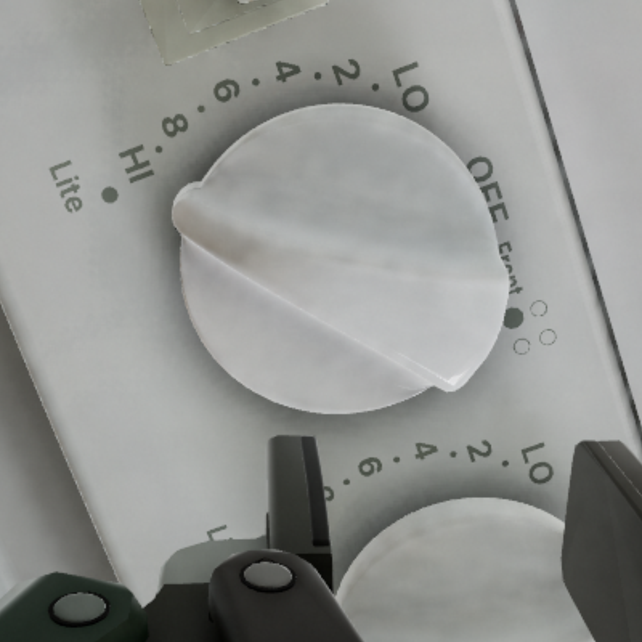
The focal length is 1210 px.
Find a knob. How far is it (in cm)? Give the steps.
Location: (333, 302)
Edge pixels: (183, 296), (492, 222)
Size in the image = √((492 − 183)² + (296 − 222)²) = 318 px
Actual size ≈ 5.0 cm
Depth = focal length × actual size ÷ size in the image = 1210 × 5.0 ÷ 318 = 19.0 cm
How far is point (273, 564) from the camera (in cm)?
12.2
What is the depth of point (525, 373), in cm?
21.0
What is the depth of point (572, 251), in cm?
20.4
